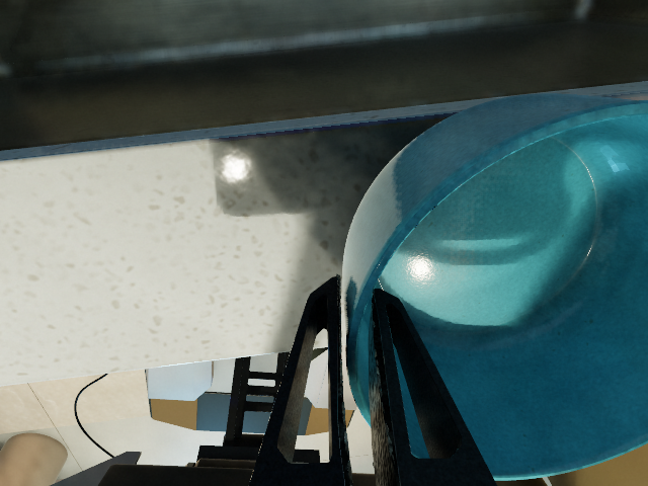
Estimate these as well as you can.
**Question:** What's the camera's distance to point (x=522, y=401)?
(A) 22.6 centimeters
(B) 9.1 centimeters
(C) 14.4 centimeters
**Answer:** C

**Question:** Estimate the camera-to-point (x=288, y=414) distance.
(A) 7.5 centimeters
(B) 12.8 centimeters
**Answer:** A

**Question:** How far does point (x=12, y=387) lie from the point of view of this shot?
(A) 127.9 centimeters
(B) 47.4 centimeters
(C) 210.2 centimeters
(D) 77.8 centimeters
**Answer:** A

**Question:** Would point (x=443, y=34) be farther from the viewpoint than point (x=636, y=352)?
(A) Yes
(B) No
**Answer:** A

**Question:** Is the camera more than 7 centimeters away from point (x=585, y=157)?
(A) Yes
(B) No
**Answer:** A

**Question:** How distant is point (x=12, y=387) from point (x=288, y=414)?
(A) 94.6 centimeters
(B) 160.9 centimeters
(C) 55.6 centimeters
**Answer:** B

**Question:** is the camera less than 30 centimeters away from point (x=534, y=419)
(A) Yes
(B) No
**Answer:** A

